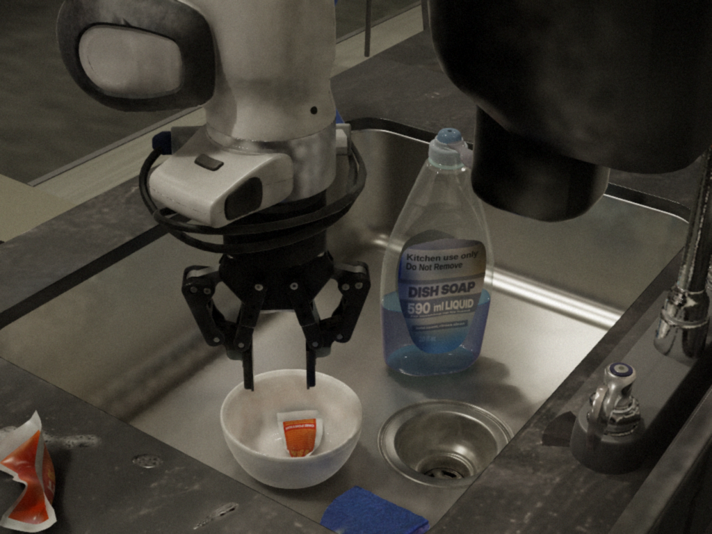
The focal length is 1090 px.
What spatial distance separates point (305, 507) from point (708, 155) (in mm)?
417

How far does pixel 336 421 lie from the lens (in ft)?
3.087

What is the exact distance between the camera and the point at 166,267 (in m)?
0.996

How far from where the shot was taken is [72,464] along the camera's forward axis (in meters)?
0.698

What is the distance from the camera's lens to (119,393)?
98.0cm

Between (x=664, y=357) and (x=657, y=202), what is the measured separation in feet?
0.982

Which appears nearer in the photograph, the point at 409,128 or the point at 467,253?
the point at 467,253

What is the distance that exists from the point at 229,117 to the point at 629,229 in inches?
19.63

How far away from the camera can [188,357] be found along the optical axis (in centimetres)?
103.8

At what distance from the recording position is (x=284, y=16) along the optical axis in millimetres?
662

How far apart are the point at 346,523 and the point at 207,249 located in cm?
24.5

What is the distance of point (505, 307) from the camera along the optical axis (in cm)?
112.4

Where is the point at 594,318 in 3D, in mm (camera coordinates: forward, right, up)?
(1103, 241, -52)

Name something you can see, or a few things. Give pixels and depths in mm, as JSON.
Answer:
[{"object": "tap handle", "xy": [614, 387], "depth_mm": 664}, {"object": "clear soap bottle", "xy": [426, 301], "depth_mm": 981}, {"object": "red orange sauce packet", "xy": [302, 438], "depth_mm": 929}]

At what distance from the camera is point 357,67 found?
1302mm

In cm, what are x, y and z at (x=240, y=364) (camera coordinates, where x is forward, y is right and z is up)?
(103.6, -11.0, -9.3)

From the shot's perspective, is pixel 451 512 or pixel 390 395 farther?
pixel 390 395

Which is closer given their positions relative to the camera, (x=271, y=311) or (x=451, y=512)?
(x=451, y=512)
